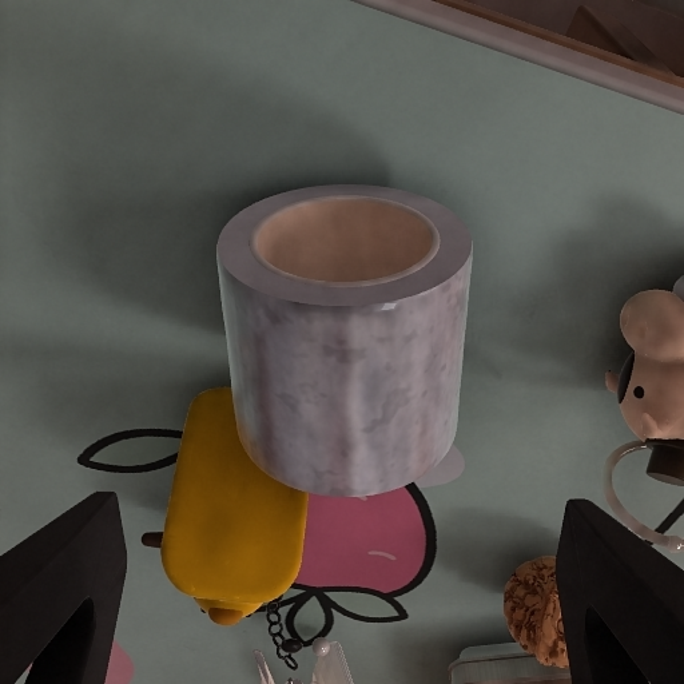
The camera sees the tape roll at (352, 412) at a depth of 13.8 cm.
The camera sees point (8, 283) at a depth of 17.8 cm.
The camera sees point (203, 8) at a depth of 14.4 cm.
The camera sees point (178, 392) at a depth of 19.5 cm.
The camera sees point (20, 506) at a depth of 22.0 cm.
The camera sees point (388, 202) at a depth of 15.5 cm.
